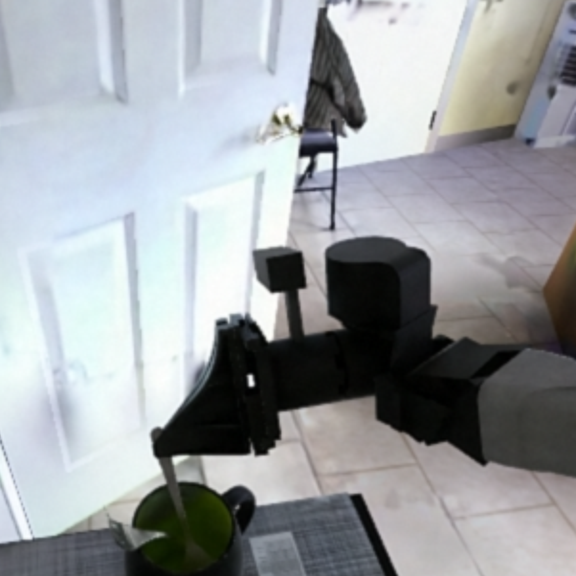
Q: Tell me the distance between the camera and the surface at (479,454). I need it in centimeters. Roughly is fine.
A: 35 centimeters.
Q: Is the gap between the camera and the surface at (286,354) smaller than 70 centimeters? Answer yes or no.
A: Yes.
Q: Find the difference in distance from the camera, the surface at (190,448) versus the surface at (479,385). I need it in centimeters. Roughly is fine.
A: 8 centimeters.
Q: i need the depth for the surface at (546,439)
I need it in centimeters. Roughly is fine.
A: 33 centimeters.
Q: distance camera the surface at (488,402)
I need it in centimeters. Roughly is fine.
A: 34 centimeters.
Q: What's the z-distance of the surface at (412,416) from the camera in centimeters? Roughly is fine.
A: 37 centimeters.
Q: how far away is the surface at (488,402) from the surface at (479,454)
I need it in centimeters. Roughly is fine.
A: 4 centimeters.
